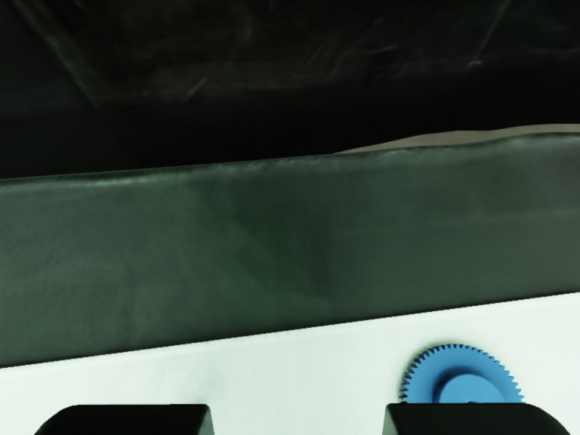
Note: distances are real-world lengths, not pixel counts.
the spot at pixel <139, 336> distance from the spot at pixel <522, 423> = 221 mm
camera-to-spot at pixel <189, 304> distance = 231 mm
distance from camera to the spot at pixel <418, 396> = 196 mm
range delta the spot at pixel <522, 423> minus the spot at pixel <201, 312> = -187 mm
